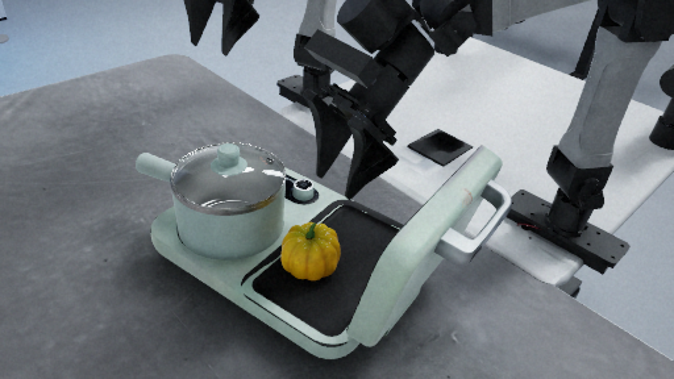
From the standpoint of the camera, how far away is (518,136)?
1.150 m

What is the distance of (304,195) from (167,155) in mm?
331

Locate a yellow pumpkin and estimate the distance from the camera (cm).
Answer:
(319,248), 69.9 cm

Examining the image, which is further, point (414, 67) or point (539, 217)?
point (539, 217)

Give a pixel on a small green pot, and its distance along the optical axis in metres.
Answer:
[194,228], 0.708 metres

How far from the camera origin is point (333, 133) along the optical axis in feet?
2.227

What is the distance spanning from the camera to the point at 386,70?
2.032 feet

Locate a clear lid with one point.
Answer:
(204,182)

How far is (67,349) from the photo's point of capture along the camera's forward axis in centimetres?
66.4

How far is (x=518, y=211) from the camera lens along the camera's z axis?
0.912 metres

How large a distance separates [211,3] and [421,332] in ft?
1.928

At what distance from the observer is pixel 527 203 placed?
93.3cm

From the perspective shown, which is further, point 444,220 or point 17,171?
point 17,171

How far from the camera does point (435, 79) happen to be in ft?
4.408

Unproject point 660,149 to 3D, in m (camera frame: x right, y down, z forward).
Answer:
(0.693, -0.086, 1.136)

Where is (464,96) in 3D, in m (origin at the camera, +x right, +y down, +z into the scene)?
(0.307, -0.224, 1.280)

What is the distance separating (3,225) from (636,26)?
93.9cm

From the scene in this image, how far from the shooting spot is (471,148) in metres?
1.102

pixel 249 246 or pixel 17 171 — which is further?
pixel 17 171

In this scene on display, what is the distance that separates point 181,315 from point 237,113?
0.555 meters

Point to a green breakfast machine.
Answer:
(391, 263)
